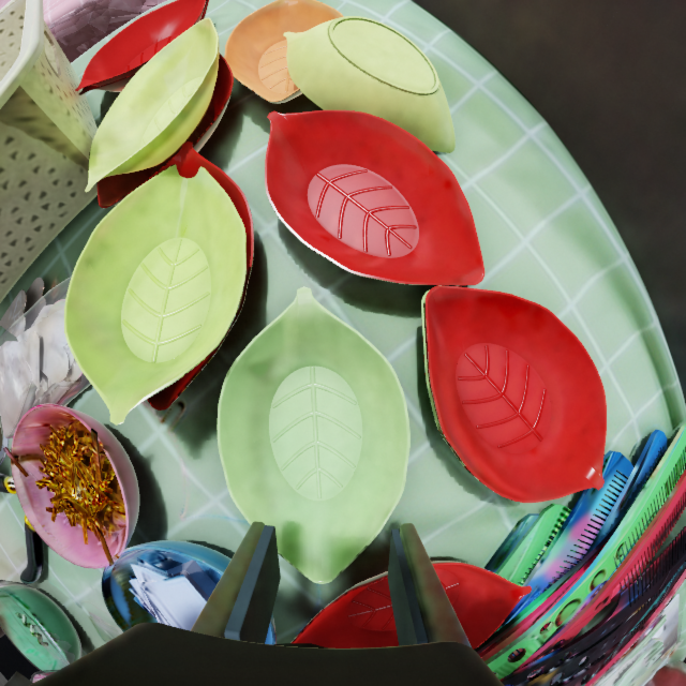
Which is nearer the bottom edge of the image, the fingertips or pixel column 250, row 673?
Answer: Pixel column 250, row 673 is closer to the bottom edge than the fingertips.
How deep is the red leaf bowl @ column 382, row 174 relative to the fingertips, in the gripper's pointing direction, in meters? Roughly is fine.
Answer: 0.07m ahead.
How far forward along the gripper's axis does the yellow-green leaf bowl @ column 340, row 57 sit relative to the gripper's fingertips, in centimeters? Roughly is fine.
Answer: It's 4cm.
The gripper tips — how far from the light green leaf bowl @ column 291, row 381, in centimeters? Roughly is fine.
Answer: roughly 8cm
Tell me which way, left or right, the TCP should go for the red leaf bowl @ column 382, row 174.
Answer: right
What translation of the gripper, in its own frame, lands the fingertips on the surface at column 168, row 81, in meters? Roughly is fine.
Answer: The gripper should go 0.10m to the left, 0.21m up and 0.06m forward.
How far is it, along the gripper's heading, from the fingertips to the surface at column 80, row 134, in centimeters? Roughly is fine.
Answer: About 4cm, forward only.
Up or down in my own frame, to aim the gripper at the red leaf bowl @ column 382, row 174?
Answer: Go up.
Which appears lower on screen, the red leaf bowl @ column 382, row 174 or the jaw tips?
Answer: In the picture, the jaw tips appear lower than the red leaf bowl @ column 382, row 174.
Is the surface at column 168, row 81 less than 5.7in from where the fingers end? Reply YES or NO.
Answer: NO
